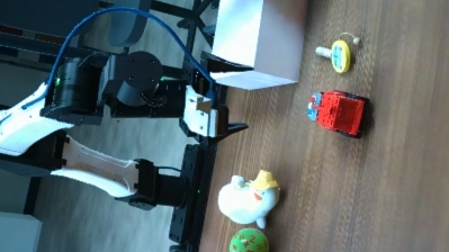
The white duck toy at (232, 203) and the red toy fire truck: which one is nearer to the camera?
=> red toy fire truck
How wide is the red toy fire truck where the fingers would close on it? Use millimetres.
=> 83
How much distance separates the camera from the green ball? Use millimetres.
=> 1107
